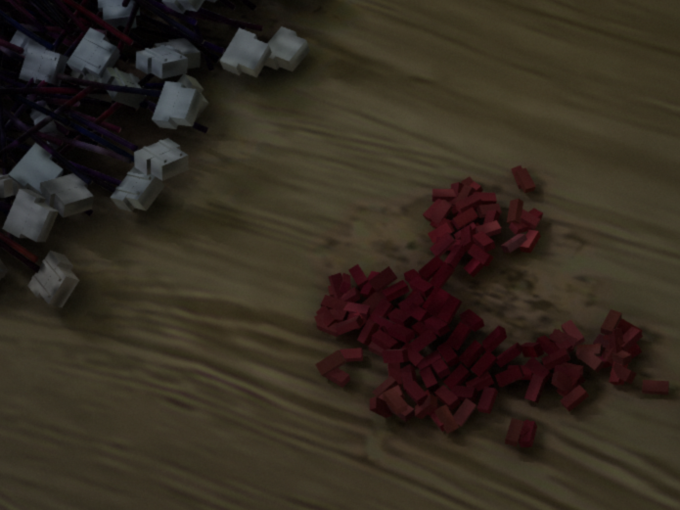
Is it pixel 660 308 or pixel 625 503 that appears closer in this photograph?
pixel 625 503

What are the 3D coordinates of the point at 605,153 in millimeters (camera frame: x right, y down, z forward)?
(65, -25, 365)

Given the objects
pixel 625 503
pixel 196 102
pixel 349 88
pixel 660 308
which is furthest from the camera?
pixel 349 88

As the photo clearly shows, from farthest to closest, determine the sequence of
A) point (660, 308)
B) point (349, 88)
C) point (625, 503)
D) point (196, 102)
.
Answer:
point (349, 88) → point (196, 102) → point (660, 308) → point (625, 503)

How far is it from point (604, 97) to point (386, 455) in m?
0.116

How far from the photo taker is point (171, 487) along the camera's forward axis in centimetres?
31.9

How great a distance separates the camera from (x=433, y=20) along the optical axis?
0.400 metres

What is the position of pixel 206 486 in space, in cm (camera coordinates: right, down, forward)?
(-2.8, 4.9, 31.8)

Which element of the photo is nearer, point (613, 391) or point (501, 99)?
point (613, 391)

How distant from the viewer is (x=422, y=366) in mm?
328

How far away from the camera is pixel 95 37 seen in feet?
1.243

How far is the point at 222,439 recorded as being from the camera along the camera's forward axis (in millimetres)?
325

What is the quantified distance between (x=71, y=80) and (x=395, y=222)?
0.296 ft

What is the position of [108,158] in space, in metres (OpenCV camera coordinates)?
(-0.059, -0.025, 0.380)

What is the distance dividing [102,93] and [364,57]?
6.9cm

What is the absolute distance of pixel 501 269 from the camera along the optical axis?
346 millimetres

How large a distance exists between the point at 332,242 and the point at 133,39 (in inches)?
3.12

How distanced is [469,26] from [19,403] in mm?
154

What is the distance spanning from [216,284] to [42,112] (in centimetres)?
6.5

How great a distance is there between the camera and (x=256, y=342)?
13.38 inches

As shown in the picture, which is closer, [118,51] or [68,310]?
[68,310]

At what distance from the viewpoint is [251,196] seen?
0.367 meters

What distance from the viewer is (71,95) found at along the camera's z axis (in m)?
0.395
